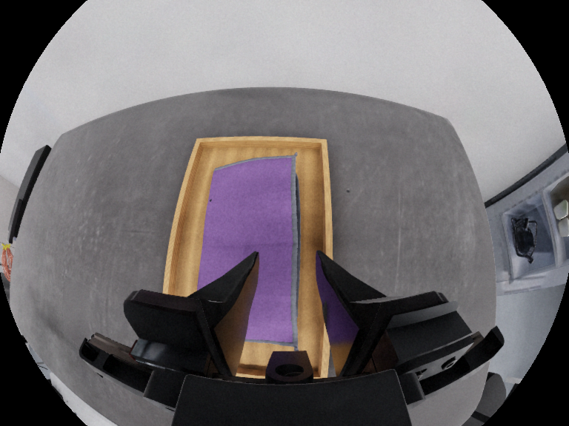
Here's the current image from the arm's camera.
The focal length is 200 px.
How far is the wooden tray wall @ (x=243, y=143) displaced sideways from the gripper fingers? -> Left 63 mm
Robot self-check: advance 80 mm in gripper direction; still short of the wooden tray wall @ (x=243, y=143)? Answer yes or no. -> Yes
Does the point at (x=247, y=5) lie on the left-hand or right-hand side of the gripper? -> Left
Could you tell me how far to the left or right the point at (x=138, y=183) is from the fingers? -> Left 256 mm
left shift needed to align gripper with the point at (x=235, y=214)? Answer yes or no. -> Yes
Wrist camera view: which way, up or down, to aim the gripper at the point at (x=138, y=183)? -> Up
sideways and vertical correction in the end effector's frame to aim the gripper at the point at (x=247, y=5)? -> Left 60 mm, up 312 mm
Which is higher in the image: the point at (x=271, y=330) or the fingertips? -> The fingertips
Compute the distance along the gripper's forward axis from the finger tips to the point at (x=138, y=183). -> Roughly 175 mm
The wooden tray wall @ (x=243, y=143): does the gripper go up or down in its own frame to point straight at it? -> Up
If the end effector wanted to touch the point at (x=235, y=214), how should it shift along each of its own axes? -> Left 60 mm, down 14 mm, forward 114 mm
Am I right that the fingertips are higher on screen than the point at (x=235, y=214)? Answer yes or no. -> No
